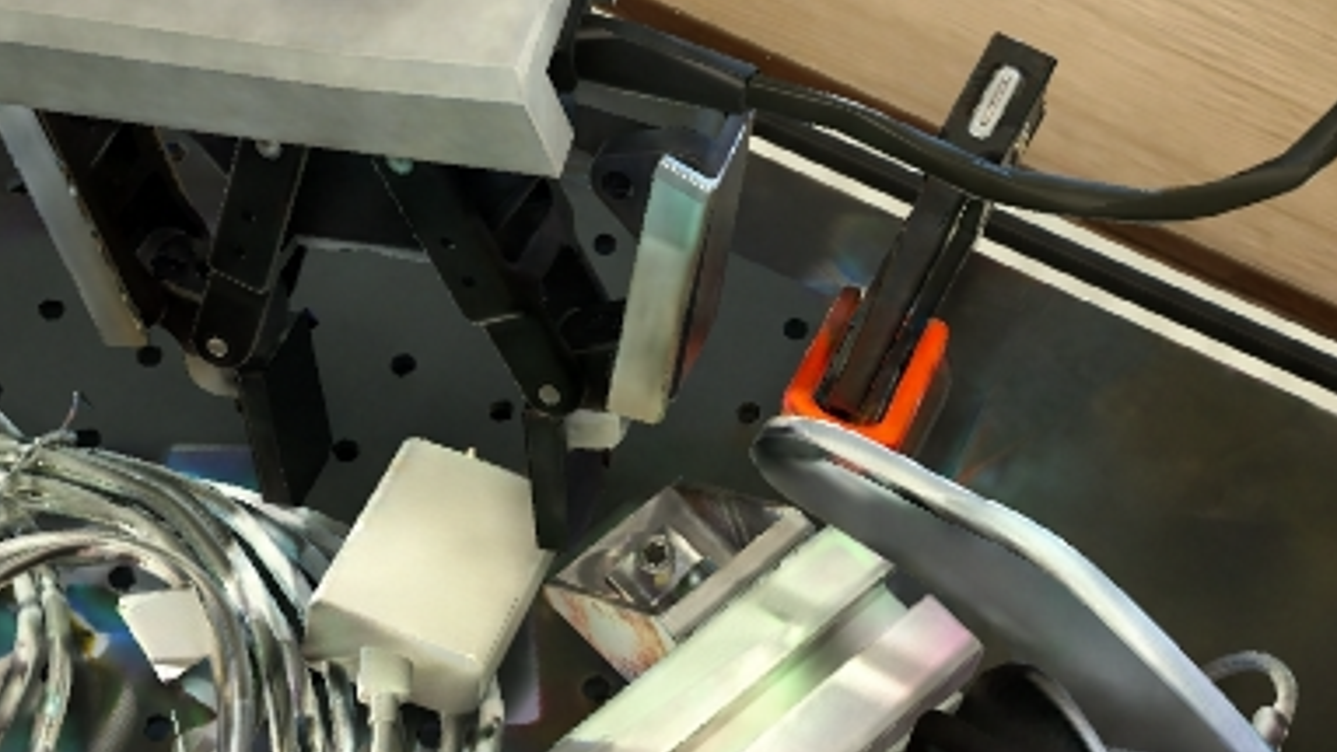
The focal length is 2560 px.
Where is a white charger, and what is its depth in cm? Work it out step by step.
Location: (439, 536)
Edge pixels: (350, 534), (520, 619)
Size in the image = √((520 - 350)² + (619 - 534)²) = 190 px
Physical size ≈ 3.9 cm
Depth = focal length × physical size / size in the image = 2560 × 3.9 / 190 = 52.5 cm
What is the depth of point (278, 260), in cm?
48.5
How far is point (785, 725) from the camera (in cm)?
49.5
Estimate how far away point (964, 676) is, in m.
0.513
